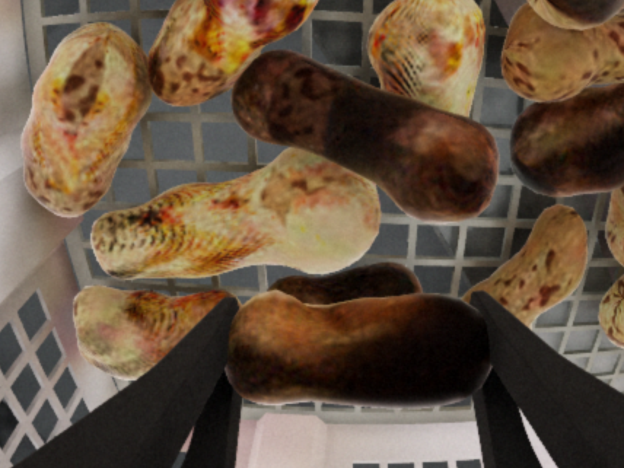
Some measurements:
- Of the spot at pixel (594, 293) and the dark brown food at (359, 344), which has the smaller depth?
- The dark brown food at (359, 344).
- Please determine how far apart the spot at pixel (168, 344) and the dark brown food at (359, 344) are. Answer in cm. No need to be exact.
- 8 cm.
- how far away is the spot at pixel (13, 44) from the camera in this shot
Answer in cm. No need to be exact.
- 13 cm.
